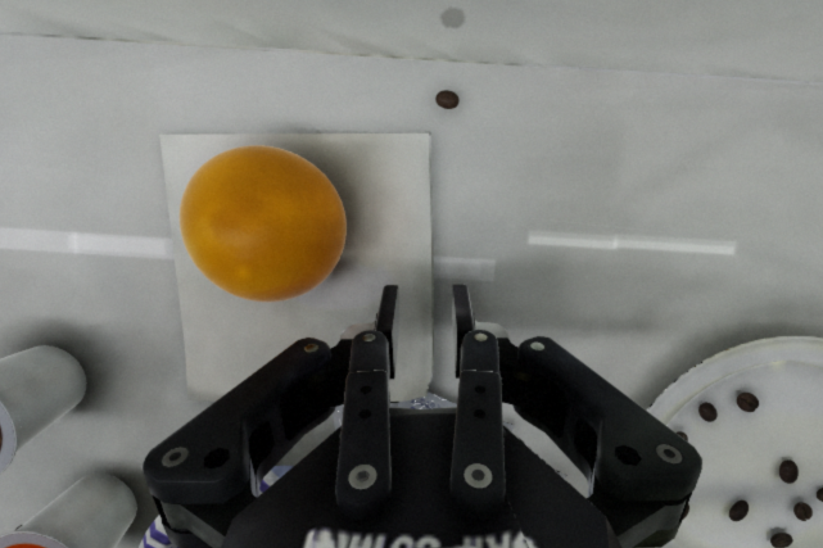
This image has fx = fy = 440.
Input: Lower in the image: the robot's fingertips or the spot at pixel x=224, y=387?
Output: In the image, the spot at pixel x=224, y=387 appears lower than the robot's fingertips.
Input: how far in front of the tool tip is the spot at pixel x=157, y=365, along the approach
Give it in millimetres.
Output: 13 millimetres ahead.
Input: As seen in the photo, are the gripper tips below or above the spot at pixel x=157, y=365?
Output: In the photo, the gripper tips are above the spot at pixel x=157, y=365.
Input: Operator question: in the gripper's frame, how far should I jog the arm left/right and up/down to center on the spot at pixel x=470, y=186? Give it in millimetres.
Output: Go 21 millimetres right and 44 millimetres up.
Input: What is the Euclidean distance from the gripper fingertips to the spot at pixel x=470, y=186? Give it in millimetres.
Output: About 58 millimetres straight-line.
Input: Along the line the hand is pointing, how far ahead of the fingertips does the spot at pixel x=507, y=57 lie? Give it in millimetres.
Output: It's 33 millimetres.
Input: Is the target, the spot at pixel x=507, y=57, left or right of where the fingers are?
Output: Easy: right.
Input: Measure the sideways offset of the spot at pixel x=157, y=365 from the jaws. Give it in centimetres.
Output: 13.8 centimetres left, approximately.
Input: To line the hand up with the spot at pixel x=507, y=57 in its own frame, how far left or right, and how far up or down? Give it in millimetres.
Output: You'd move 34 millimetres right and 100 millimetres up.
